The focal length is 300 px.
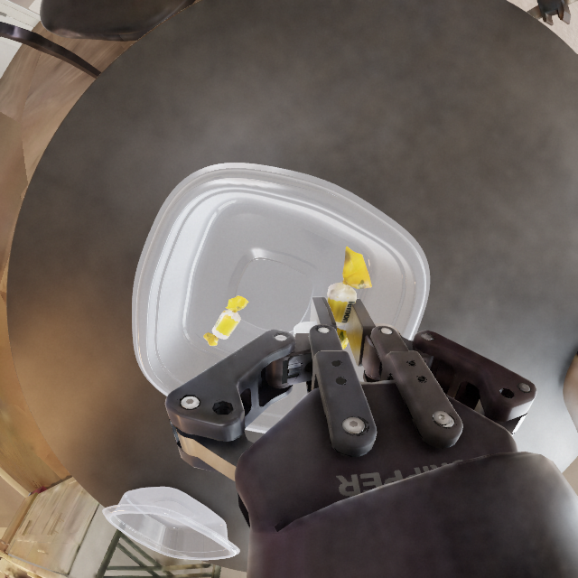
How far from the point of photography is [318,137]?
0.181 meters

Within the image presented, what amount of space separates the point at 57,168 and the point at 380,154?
0.255 meters

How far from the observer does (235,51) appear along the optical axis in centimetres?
15.7

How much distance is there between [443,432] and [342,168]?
17.3 centimetres

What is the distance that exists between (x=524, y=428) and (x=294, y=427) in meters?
0.434

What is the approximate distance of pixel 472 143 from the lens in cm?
17.9

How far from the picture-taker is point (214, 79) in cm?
16.5

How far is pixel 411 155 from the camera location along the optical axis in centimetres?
18.5

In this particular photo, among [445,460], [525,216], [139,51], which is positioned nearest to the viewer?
[445,460]

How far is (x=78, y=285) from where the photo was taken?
216 mm

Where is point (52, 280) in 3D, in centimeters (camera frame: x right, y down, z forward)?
(-21.7, -0.8, 21.4)

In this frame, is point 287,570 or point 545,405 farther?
point 545,405

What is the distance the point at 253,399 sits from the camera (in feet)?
0.332

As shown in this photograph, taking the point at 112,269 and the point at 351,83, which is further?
the point at 112,269

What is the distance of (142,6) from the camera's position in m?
0.333

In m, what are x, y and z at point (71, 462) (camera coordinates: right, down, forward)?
(-0.333, 0.266, 0.315)

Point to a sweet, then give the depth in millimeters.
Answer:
(353,260), 151 millimeters

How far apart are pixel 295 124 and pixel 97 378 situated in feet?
0.961
